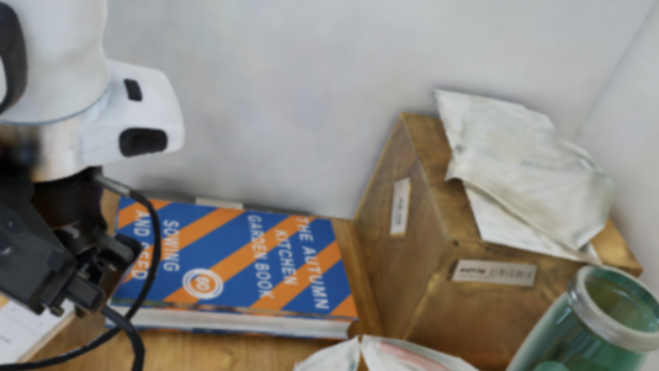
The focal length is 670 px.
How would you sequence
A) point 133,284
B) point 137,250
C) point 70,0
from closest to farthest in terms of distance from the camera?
point 70,0 < point 137,250 < point 133,284

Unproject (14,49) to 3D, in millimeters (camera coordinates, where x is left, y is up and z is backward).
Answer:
(149, 64, -318)

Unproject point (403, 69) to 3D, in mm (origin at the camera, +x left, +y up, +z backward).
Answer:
(-79, 124, -722)

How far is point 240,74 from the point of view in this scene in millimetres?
695

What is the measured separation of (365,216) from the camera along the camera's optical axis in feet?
2.599

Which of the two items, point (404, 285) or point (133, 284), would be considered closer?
point (133, 284)

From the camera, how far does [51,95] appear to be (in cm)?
36.8

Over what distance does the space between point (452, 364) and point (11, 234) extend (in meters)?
0.419

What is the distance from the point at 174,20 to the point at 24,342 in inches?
12.72

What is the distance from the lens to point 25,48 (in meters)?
0.332

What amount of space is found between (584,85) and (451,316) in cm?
32.5

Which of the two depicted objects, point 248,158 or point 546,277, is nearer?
point 546,277

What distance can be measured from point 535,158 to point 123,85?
0.437 meters

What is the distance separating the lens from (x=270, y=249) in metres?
0.698

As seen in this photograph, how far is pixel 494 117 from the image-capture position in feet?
2.383

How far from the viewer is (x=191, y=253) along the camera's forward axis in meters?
0.658

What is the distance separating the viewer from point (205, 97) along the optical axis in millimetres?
705

